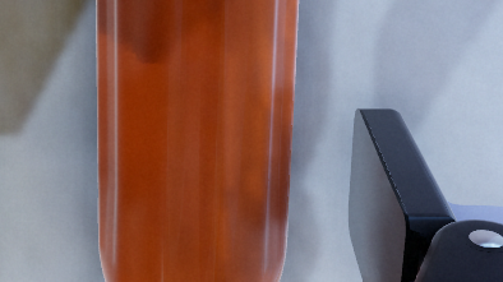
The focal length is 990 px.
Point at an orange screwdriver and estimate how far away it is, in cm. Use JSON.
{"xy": [187, 188], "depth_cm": 13.9}
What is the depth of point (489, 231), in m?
0.11
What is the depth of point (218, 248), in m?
0.14
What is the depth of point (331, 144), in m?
0.17
